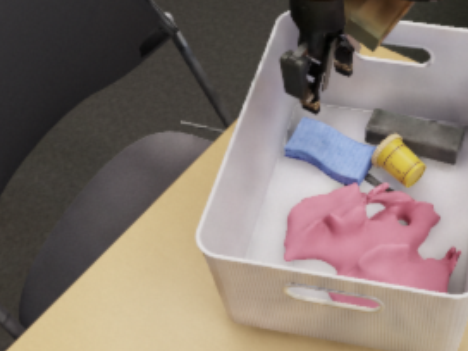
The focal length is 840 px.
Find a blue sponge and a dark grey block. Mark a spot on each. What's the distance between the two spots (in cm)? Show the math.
Blue sponge: pixel (310, 141), depth ≈ 109.9 cm
Dark grey block: pixel (420, 143), depth ≈ 108.6 cm
Gap in the image plane ≈ 14.3 cm
Depth gap = 109.9 - 108.6 = 1.3 cm
Distance = sqrt(gap in the image plane^2 + depth gap^2) = sqrt(14.3^2 + 1.3^2) = 14.4 cm
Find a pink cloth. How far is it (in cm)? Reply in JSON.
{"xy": [365, 240], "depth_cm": 100.8}
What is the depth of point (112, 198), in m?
1.359
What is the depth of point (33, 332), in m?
0.973
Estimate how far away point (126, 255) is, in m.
1.034
